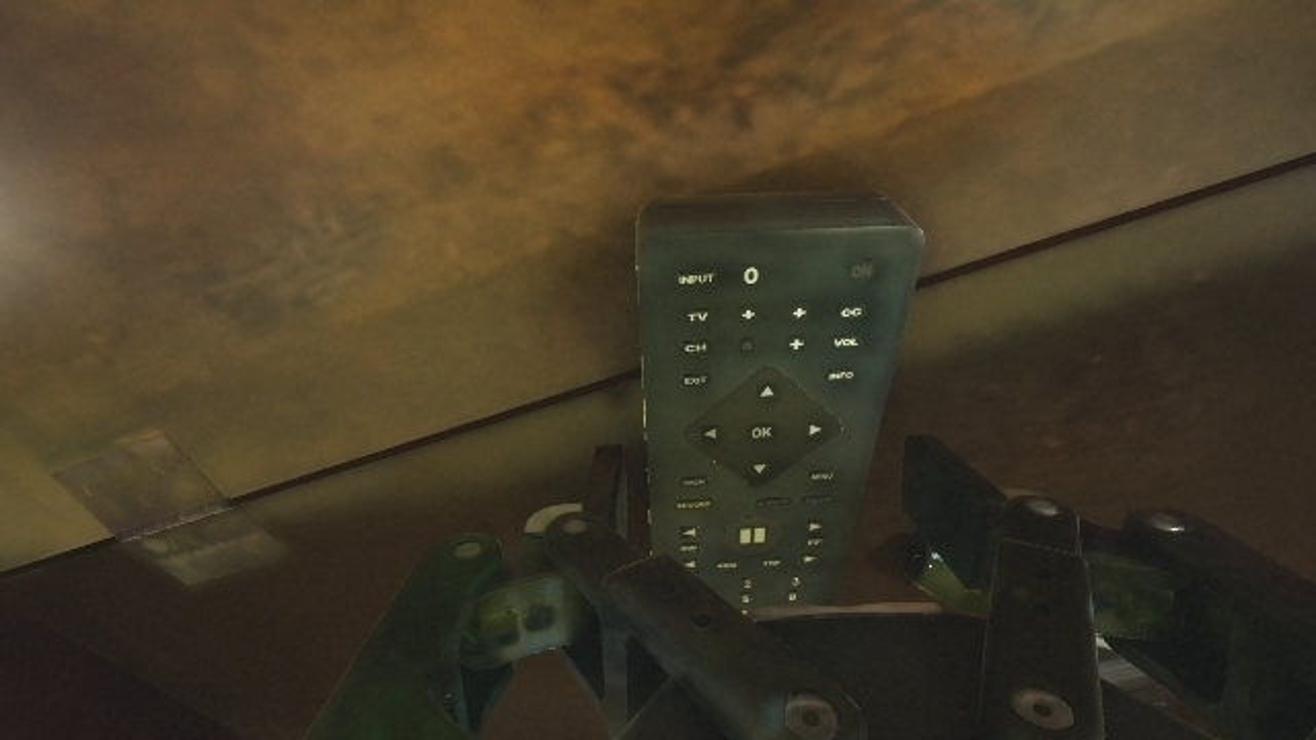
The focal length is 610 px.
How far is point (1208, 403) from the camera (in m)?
0.177
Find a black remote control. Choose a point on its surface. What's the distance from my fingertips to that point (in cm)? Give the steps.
Where the fingertips would meet: pixel (756, 460), depth ≈ 16.8 cm
Black remote control: pixel (792, 352), depth ≈ 12.8 cm
Forward = object depth − fingertip depth = 12.8 − 16.8 = -4.0 cm
Right of the fingertips ≈ 0.1 cm
Down from the fingertips ≈ -2.9 cm
Total distance = √(forward² + right² + down²) = √((-4.0)² + 0.1² + (-2.9)²) = 4.9 cm
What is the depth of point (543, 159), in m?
0.137
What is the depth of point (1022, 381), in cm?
17.0
